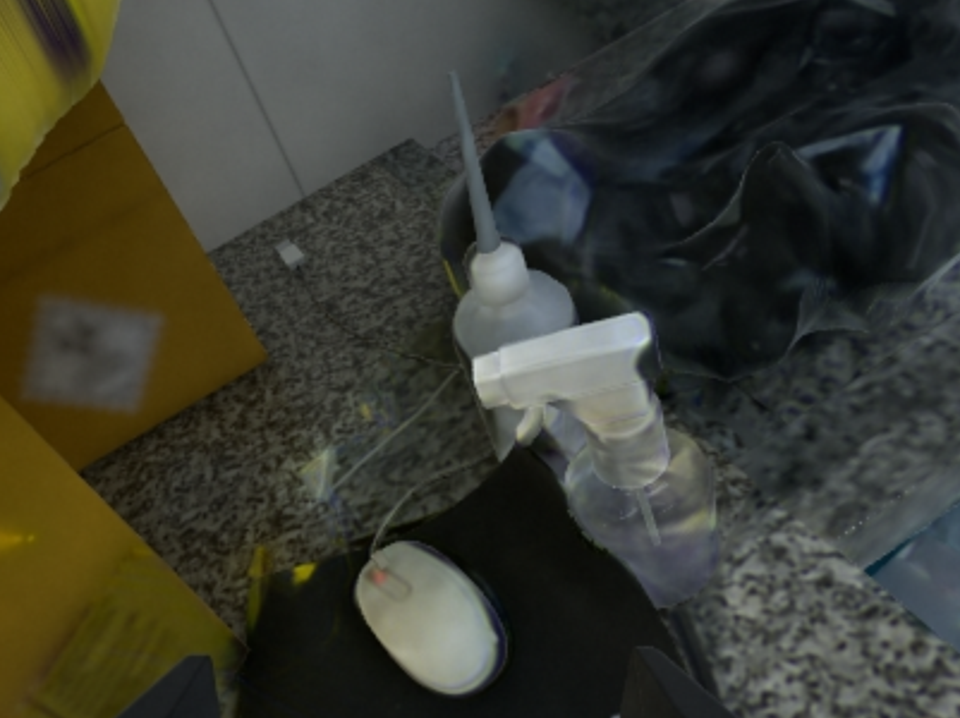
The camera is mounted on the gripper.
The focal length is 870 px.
Horizontally, the clear spray bottle @ (673, 546) is offset from the gripper to the right.
The crumpled black plastic bag @ (700, 192) sits 41.5 centimetres from the gripper's fingertips.
The gripper's remaining advance to be level with the white computer mouse @ (460, 647) is 20.1 centimetres.
The clear spray bottle @ (673, 546) lies ahead of the gripper tips, along the gripper axis, by 20.2 centimetres.
The lateral move that lines the hand up with the white computer mouse @ (460, 647) is 1.4 centimetres right.
